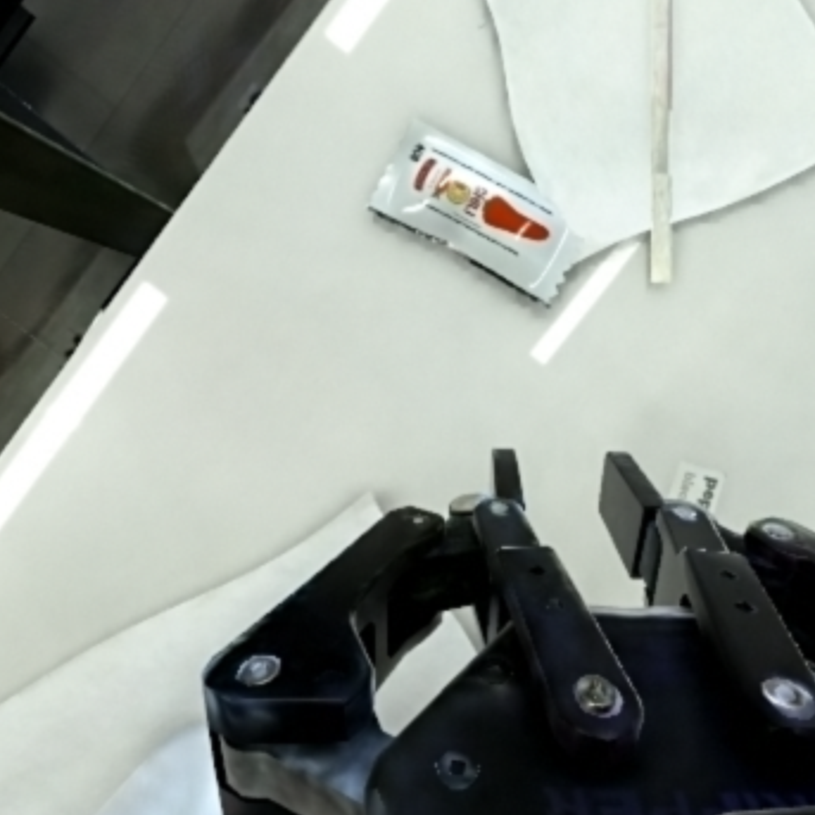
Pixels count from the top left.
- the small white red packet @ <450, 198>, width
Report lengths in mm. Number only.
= 41
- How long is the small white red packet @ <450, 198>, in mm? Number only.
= 86
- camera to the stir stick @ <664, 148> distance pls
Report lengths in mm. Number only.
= 226
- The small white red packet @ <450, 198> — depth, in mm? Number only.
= 223
